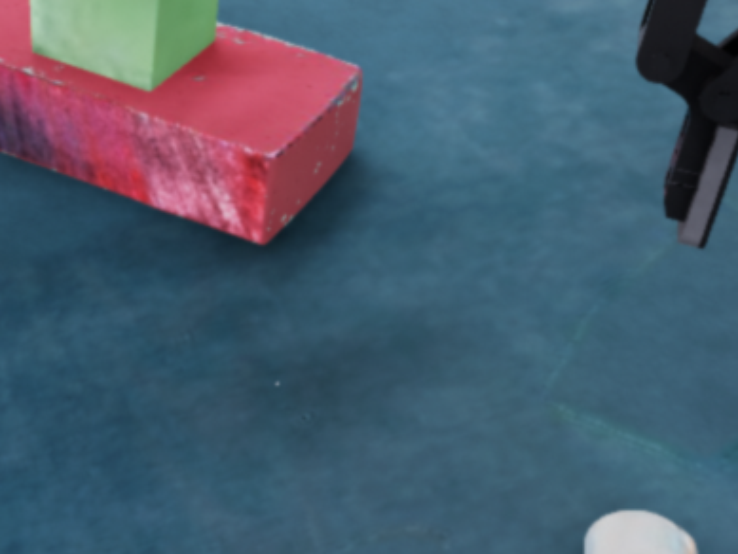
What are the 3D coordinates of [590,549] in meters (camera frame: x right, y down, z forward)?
(0.074, 0.092, 0.453)

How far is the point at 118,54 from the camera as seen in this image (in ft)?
1.972

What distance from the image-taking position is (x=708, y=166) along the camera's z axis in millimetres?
348

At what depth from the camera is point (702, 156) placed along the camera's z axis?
0.351 meters

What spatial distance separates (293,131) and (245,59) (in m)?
0.074

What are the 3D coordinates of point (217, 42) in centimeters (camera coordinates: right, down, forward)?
(-7.8, -12.1, 65.8)

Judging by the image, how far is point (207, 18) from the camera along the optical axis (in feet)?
2.098

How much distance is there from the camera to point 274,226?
1.988 feet

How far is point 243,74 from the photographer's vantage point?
634mm

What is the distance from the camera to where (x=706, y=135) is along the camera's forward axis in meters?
0.348

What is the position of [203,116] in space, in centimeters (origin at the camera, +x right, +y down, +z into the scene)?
(-7.7, -7.5, 59.5)

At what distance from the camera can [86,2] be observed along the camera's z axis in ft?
1.943

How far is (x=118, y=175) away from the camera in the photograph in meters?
0.614
